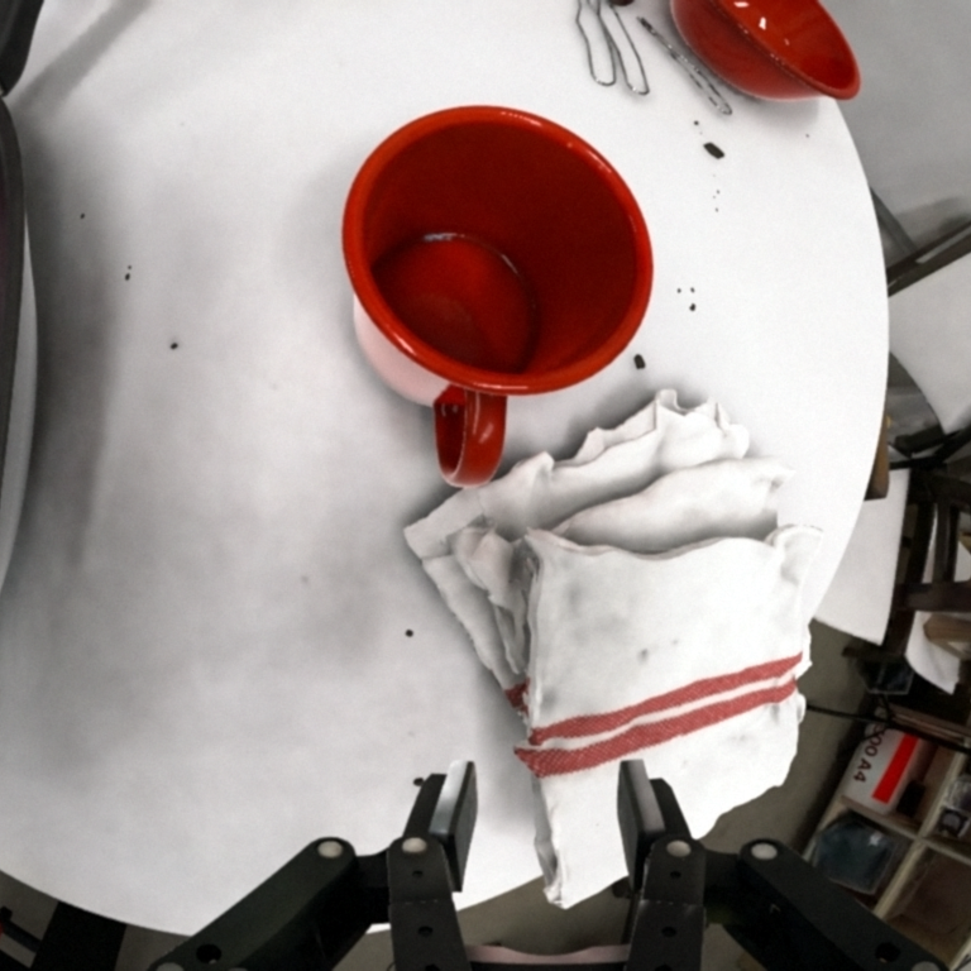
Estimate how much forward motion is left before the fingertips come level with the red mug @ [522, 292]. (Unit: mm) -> 81 mm
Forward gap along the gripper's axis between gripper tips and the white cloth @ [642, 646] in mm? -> 58 mm
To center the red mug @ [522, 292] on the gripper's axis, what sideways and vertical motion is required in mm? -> left by 11 mm and up by 170 mm
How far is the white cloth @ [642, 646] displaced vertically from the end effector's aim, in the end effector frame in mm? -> up by 23 mm
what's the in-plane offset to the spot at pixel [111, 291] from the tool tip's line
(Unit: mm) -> left by 177 mm and up by 167 mm
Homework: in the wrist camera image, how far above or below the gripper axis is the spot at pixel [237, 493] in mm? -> up by 84 mm
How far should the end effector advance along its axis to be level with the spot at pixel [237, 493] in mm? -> 37 mm
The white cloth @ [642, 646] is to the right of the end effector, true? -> yes
